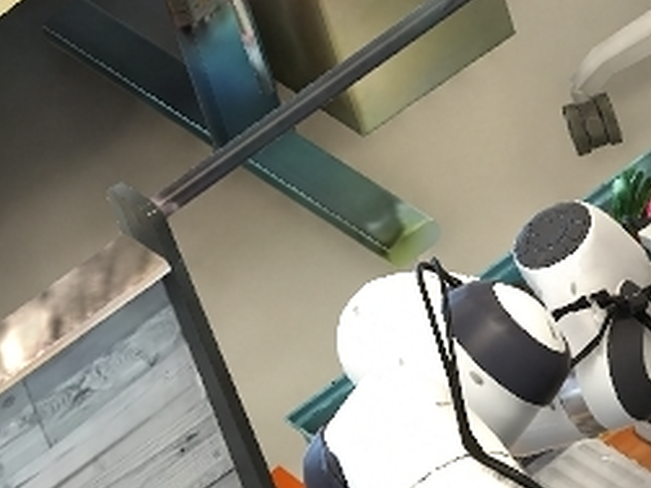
how much further is the point at (304,395) than the radish seen at (618,203) from the cam
Answer:
Taking the radish seen at (618,203) as the reference, the point at (304,395) is farther away by 1.10 m.
What is the distance between the radish seen at (618,203) and the point at (22,128), measured point to point?
Answer:
Straight-line distance, the radish seen at (618,203) to the point at (22,128): 1.72 m.
what is distance of the point at (579,133) to the camera
Answer:
The point at (579,133) is at a depth of 5.83 m.
For this image, determine the depth of the point at (543,232).
Answer:
The range from the camera to the point at (543,232) is 4.16 m.
Where along the depth axis is the point at (276,219), counting from the camera?
Answer:
In this image, the depth of the point at (276,219) is roughly 5.93 m.
What is the distance between the point at (328,380) and the point at (543,232), measured point to point?
Answer:
From the point at (328,380) to the point at (543,232) it is 1.54 m.
What distance is the point at (328,380) from the camera at?
Answer:
Along the camera's viewing axis, the point at (328,380) is 5.69 m out.
Please tell me the depth of the point at (118,162) as seen from the camera.
Answer:
By my estimate, the point at (118,162) is 6.09 m from the camera.
